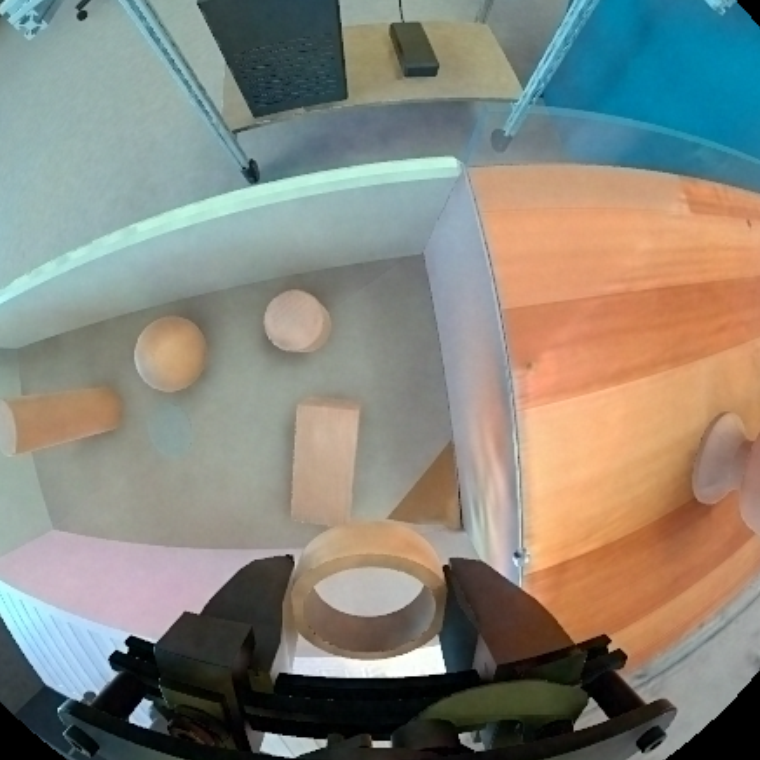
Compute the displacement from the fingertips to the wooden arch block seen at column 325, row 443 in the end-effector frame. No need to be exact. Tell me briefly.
Move 1 in left, 1 in up and 3 in forward.
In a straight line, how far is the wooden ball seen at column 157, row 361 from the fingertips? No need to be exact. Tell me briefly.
roughly 5 in
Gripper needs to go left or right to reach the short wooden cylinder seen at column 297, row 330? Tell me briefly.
The answer is left.
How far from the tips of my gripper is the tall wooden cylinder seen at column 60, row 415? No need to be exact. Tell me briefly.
About 7 in straight-line.
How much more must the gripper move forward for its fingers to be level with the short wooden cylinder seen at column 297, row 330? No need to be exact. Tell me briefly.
That'd be 3 in.
